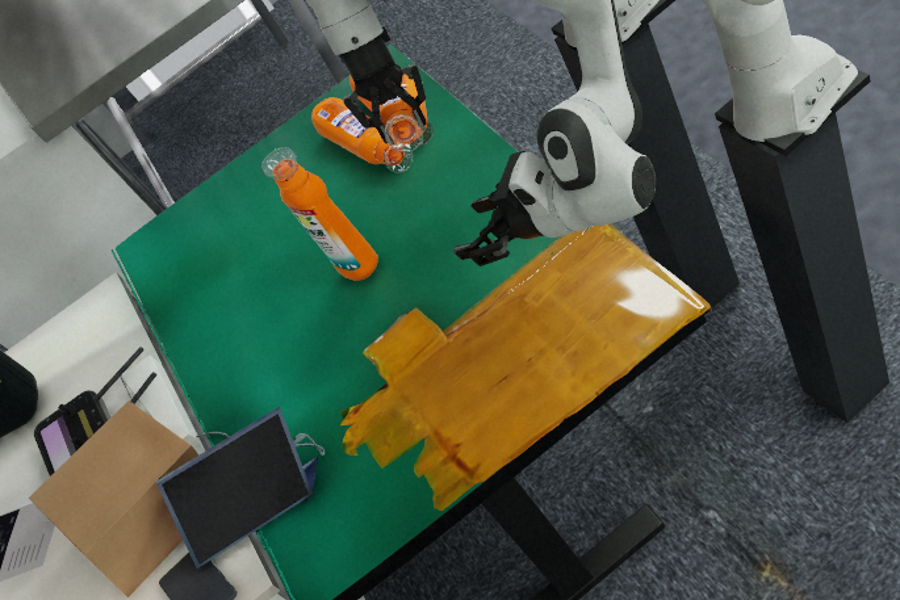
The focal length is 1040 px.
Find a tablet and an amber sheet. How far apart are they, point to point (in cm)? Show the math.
Tablet: pixel (196, 498), depth ≈ 168.5 cm
Amber sheet: pixel (569, 339), depth ≈ 173.3 cm
Difference across the image ≈ 65.9 cm
Depth difference = 173.3 − 168.5 = 4.8 cm
Total distance = √(difference across the image² + depth difference²) = √(65.9² + 4.8²) = 66.1 cm
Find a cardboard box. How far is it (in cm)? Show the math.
Position in the image: (118, 500)
Opposite edges: (82, 445), (179, 542)
Span in pixels = √((179 − 82)² + (542 − 445)²) = 137 px
Actual span ≈ 24.8 cm
Depth = focal length × actual span / span in pixels = 1040 × 24.8 / 137 = 188.3 cm
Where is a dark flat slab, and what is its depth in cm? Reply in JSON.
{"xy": [181, 584], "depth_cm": 172.5}
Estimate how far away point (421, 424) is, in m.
1.739
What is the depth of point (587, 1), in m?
1.329
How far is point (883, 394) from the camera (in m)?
2.374
